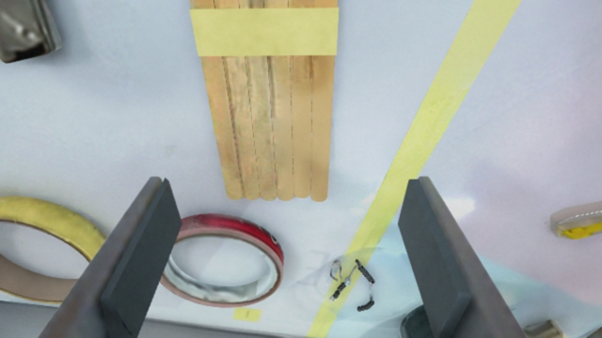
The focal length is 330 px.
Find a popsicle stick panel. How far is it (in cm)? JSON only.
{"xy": [229, 40], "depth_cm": 13.7}
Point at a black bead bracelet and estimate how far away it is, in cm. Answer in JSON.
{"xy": [369, 276], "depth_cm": 23.2}
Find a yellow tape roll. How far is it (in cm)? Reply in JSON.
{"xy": [74, 228], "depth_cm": 19.3}
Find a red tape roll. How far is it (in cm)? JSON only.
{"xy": [229, 228], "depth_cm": 19.1}
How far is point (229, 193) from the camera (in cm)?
18.7
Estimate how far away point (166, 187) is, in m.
0.106
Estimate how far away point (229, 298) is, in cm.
23.7
